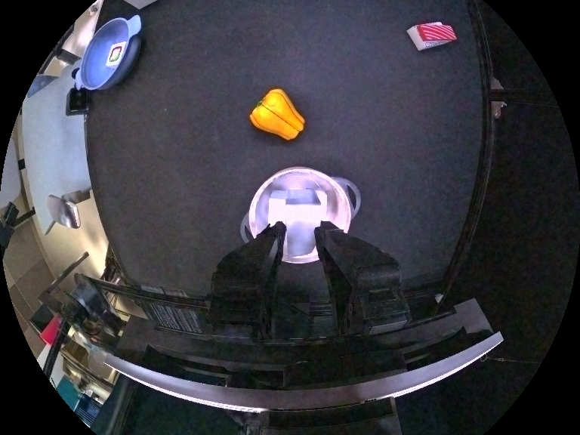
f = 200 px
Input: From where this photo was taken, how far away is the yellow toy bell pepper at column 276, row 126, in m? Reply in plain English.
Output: It's 0.20 m away.
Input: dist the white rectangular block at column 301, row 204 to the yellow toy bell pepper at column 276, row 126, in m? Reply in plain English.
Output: Somewhere around 0.12 m.
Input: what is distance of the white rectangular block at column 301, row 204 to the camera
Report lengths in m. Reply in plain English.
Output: Its depth is about 0.12 m.
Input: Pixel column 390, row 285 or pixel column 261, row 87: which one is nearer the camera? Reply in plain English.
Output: Pixel column 390, row 285 is nearer.
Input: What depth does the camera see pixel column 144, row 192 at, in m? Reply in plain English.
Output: 0.27 m or so.
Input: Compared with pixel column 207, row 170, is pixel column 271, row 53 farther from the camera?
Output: no
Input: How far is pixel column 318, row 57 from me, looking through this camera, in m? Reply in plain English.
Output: It's 0.20 m away.
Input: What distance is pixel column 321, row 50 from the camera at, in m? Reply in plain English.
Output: It's 0.19 m away.
